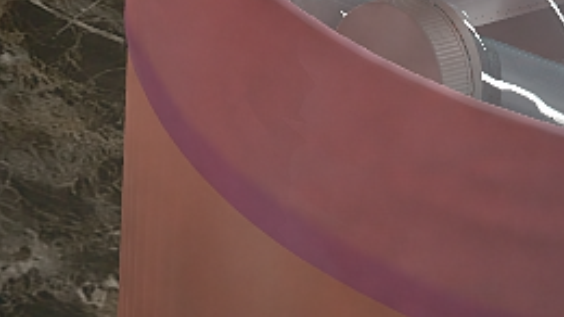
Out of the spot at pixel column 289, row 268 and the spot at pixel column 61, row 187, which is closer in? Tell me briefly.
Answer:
Closer: the spot at pixel column 289, row 268
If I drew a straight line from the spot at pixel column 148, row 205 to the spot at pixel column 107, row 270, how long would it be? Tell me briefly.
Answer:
Around 0.304 meters, point to point.
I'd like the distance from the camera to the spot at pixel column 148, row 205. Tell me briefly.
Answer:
Maybe 0.799 meters.
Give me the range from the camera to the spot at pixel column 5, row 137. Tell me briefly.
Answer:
About 1.151 meters from the camera.
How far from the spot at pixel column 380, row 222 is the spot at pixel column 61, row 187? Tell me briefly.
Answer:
Somewhere around 0.427 meters.
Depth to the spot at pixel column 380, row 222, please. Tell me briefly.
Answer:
I'd say 0.717 meters.
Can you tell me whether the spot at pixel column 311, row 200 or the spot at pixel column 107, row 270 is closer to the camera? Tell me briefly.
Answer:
The spot at pixel column 311, row 200 sits closer.
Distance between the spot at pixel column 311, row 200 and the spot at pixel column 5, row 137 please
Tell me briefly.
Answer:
0.438 meters
